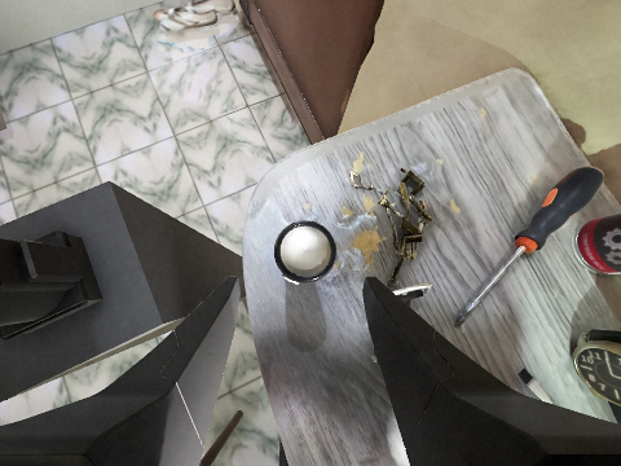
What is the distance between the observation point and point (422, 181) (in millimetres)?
246

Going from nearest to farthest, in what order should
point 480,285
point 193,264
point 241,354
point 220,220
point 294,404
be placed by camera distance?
point 294,404, point 480,285, point 193,264, point 241,354, point 220,220

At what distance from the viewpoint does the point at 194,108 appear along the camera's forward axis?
121.0cm

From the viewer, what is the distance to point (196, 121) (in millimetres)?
1199

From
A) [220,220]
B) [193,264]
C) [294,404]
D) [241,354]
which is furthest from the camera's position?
[220,220]

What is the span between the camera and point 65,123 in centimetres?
113.8

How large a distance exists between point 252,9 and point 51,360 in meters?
1.428

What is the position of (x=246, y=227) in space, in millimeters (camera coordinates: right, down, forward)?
(-59, -5, 232)

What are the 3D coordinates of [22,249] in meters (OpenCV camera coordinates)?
(-0.184, 0.011, 0.155)

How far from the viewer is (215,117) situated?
1211 mm

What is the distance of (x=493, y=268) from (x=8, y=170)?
5.725 ft

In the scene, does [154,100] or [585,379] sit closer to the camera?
[585,379]

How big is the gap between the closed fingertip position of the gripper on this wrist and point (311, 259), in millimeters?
17

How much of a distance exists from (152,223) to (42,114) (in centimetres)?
147.1

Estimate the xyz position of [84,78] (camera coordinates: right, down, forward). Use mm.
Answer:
(-1087, -738, 1188)

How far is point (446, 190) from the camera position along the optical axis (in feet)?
0.840

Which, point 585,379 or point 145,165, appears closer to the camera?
point 585,379

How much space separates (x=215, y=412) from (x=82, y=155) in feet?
4.056

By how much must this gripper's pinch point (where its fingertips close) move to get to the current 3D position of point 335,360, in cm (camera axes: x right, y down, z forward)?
(2.4, 8.2, 10.4)

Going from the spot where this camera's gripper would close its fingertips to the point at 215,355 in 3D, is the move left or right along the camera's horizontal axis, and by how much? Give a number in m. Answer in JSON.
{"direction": "left", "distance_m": 0.027}

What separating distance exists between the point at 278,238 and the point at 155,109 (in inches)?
55.50

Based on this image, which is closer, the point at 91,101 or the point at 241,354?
the point at 241,354

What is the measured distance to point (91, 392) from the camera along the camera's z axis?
37.49 inches

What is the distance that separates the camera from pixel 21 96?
1.142m

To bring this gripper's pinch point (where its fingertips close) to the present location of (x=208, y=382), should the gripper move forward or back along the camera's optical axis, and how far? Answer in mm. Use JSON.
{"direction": "back", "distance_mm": 33}

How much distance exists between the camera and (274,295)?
22.3 cm

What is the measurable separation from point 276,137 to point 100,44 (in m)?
0.999
